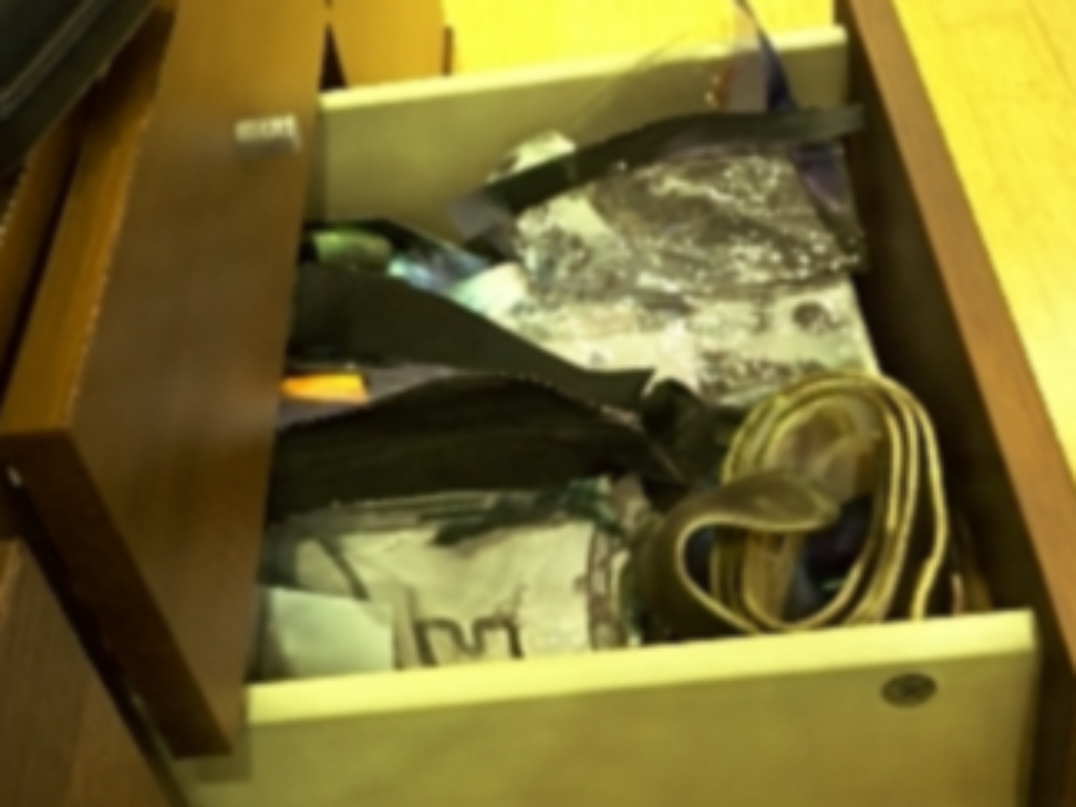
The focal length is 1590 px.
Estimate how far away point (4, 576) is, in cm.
28.9
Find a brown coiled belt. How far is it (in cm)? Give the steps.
Pixel: (831, 443)
Edges: (664, 516), (955, 487)
Size in the image = √((955 − 664)² + (516 − 487)²) = 292 px
Physical size ≈ 9.4 cm
Depth = focal length × physical size / size in the image = 1590 × 9.4 / 292 = 51.2 cm
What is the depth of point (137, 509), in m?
0.35
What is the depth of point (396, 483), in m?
0.48
